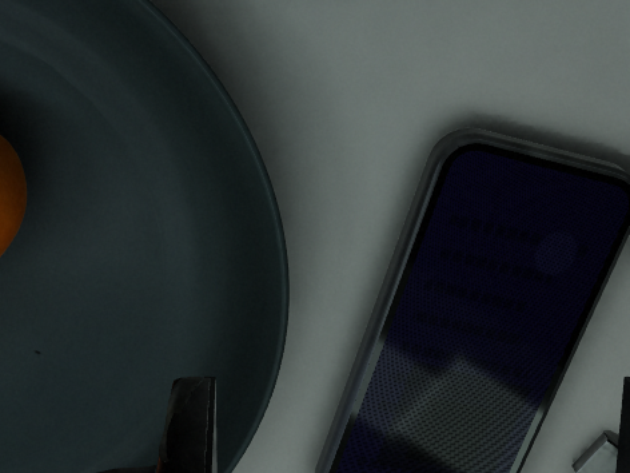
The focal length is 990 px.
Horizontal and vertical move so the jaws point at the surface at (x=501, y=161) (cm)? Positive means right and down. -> (6, -2)
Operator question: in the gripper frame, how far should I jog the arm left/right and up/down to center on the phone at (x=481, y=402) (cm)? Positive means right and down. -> (6, 7)
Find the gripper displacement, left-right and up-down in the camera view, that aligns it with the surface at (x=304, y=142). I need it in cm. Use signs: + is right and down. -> (-1, -2)
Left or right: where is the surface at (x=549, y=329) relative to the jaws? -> right
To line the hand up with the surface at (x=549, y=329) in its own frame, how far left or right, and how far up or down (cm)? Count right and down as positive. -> (8, 4)
